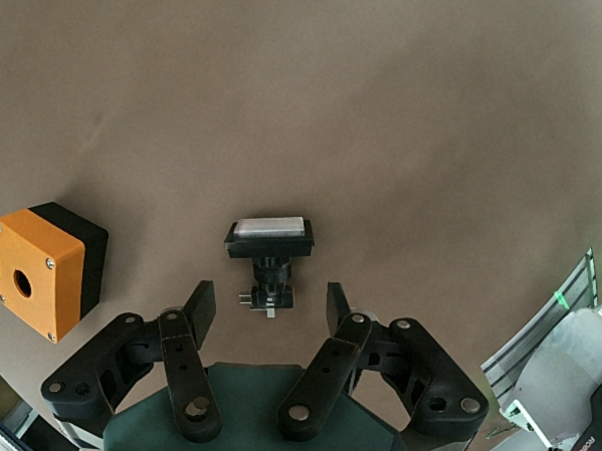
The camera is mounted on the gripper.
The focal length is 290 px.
Is the point at (397, 75) rightward of where the gripper currently is?
a) No b) Yes
b) Yes
Give me the side offset to the point at (155, 307), measured from the fingertips.
a) 10 centimeters left b) 10 centimeters right
a) 10 centimeters left
how do i move the hand so it points straight at the point at (93, 0), left/right and up/down
a) 15 centimeters left, then 22 centimeters up b) 15 centimeters left, then 22 centimeters down c) 15 centimeters right, then 22 centimeters down d) 15 centimeters right, then 22 centimeters up
a) 15 centimeters left, then 22 centimeters up
